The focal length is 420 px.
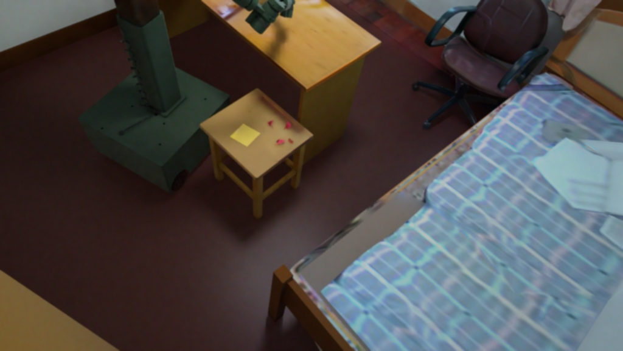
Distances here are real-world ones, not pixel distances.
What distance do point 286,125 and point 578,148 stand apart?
4.996ft

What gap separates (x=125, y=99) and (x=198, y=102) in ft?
1.247

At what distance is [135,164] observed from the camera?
7.231 ft

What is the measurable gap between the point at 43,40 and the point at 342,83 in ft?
6.547

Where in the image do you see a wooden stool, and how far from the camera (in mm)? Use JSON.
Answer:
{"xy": [254, 162], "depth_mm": 1911}

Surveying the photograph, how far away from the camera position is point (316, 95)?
202.7cm

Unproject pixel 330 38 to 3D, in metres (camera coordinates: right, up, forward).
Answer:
(0.089, 0.653, 2.006)

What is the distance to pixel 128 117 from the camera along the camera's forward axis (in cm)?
217.7

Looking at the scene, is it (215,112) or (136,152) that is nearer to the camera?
(136,152)

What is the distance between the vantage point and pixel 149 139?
6.953 ft

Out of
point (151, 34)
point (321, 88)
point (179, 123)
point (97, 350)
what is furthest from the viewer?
point (179, 123)

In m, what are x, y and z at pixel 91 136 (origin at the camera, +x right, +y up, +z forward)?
(-1.170, 0.206, 2.233)

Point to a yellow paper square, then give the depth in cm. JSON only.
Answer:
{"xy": [239, 135], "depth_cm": 198.1}

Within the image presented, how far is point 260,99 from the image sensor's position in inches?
83.45

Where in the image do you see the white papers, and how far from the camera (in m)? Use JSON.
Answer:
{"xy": [581, 189], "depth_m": 2.036}

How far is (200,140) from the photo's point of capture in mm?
2270

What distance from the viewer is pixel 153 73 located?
1.975 meters

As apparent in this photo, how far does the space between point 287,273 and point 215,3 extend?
1352mm

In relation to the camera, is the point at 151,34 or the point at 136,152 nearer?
the point at 151,34

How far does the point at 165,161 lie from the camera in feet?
6.760
